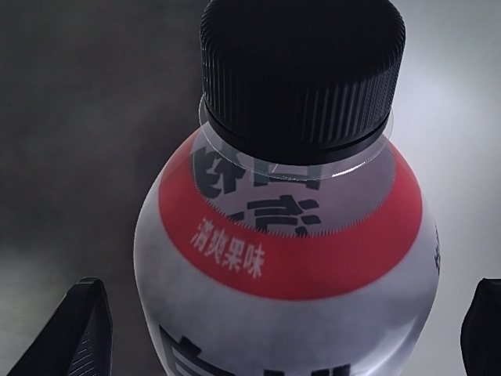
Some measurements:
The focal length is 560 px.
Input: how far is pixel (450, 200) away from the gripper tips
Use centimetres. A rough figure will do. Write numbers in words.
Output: fourteen centimetres
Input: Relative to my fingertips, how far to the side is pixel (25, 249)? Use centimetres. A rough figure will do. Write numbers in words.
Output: left: six centimetres
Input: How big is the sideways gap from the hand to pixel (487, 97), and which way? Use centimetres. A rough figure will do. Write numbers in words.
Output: right: eight centimetres
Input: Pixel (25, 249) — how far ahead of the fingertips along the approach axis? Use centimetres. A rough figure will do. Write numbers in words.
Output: one centimetre
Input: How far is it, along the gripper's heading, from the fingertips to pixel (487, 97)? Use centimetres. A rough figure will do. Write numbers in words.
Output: nine centimetres
